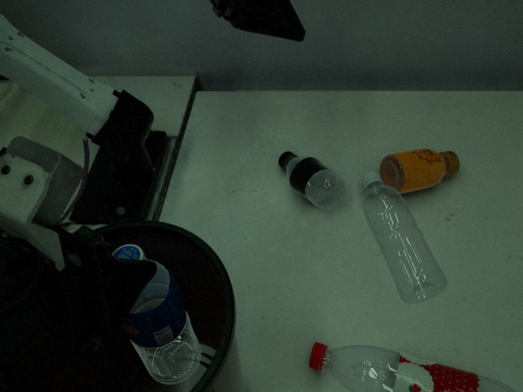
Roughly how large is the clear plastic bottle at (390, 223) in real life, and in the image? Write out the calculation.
Physical size ≈ 19.8 cm
Opposite edges: (369, 180), (428, 299)
Size in the image = √((428 − 369)² + (299 − 180)²) = 133 px
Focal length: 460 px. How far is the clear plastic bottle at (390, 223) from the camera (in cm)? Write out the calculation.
Distance = focal length × physical size ÷ size in the image = 460 × 19.8 ÷ 133 = 68.5 cm
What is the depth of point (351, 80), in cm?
95.2
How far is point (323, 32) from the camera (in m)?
0.872
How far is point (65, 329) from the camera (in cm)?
32.7
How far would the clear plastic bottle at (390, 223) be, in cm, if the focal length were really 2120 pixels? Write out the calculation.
Distance = focal length × physical size ÷ size in the image = 2120 × 19.8 ÷ 133 = 315.6 cm
